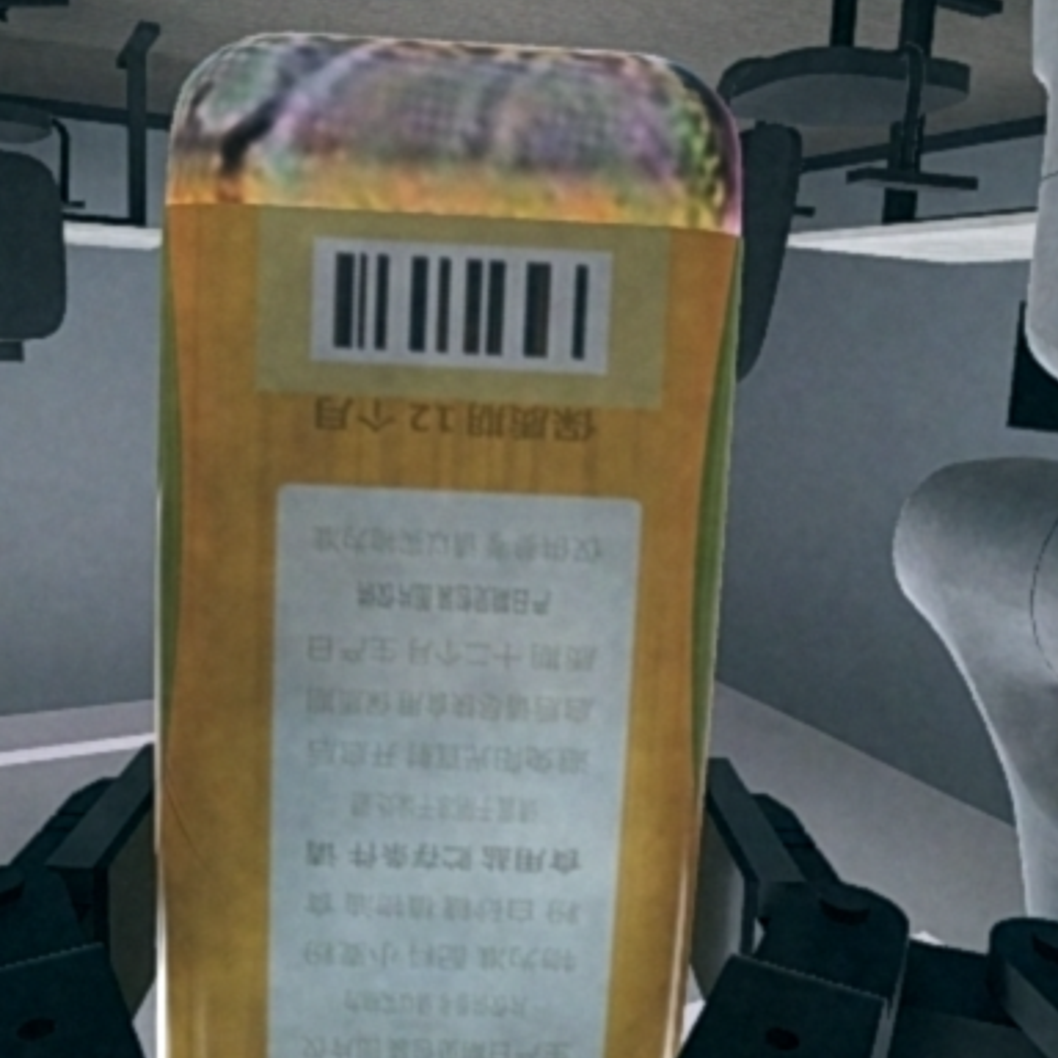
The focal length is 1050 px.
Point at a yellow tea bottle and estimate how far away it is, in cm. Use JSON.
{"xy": [505, 359], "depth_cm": 9.6}
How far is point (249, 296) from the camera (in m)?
0.10
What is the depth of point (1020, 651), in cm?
51.8
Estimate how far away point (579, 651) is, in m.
0.10
